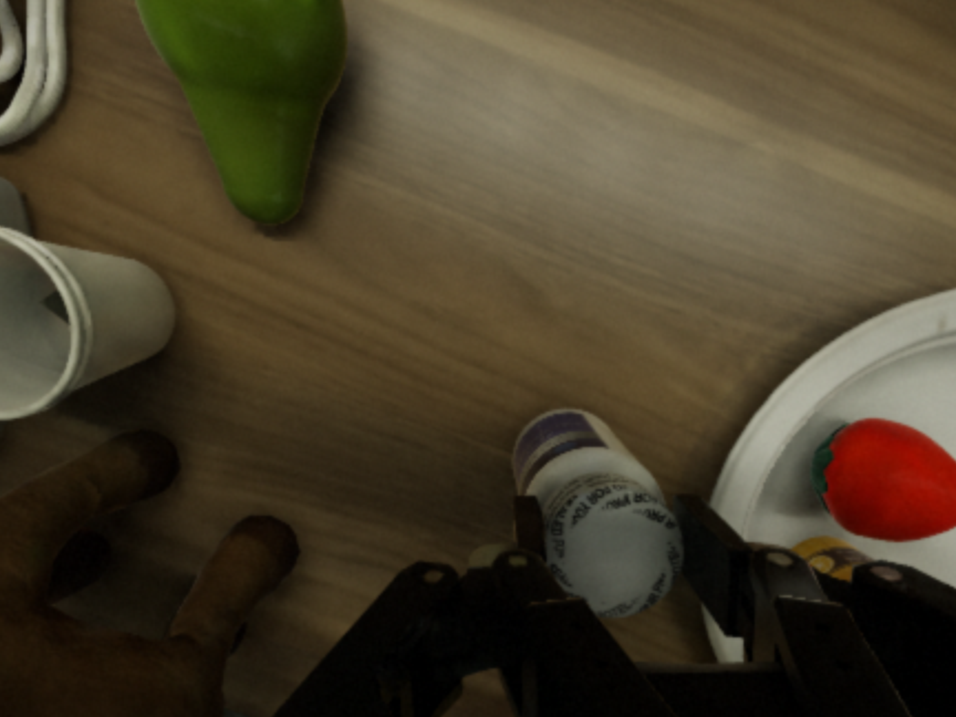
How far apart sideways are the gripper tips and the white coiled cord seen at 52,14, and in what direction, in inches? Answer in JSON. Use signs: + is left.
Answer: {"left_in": 8.1}
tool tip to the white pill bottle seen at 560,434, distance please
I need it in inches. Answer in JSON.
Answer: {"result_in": 1.5}
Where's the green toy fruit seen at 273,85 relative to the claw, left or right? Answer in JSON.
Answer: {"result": "left"}
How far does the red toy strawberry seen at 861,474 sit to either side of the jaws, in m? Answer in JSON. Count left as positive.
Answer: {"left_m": -0.098}
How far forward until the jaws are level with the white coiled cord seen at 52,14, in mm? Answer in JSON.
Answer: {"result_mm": 62}
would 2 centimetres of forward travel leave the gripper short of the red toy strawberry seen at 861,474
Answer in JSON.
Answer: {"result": true}
